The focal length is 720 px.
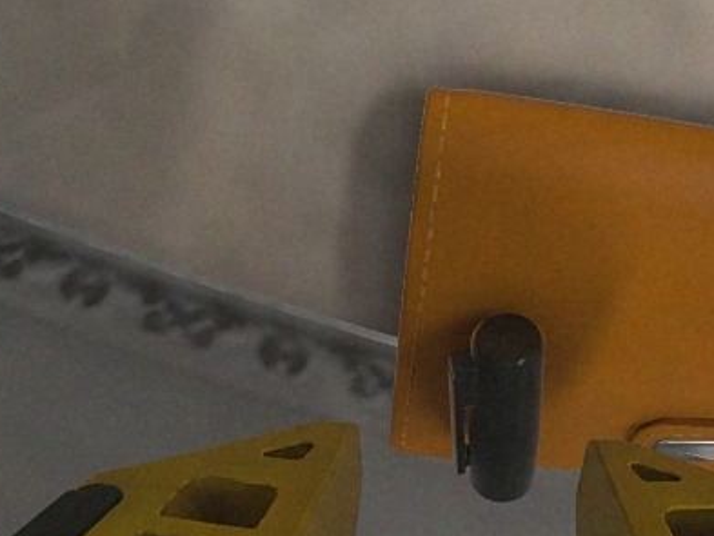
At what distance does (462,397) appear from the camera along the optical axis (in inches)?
3.81

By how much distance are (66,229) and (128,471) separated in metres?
0.140

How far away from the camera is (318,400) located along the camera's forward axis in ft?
0.632

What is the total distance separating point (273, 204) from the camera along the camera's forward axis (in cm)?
11.0

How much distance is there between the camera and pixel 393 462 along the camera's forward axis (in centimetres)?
18.6

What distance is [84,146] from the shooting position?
0.108 m

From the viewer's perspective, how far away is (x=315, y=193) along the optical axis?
0.353 feet

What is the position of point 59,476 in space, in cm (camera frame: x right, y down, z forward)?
(-7.1, 5.0, 15.7)

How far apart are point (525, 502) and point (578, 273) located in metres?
0.117

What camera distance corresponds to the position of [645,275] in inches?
3.50

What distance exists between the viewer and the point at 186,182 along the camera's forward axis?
0.110m

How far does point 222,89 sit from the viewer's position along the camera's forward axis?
0.097 meters

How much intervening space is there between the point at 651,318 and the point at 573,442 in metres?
0.038

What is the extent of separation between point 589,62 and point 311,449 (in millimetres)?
60

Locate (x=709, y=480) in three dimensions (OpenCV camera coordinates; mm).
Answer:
(39, 25, 73)

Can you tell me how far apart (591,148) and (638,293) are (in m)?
0.023

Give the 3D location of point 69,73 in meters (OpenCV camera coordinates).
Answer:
(-0.044, -0.028, 0.099)
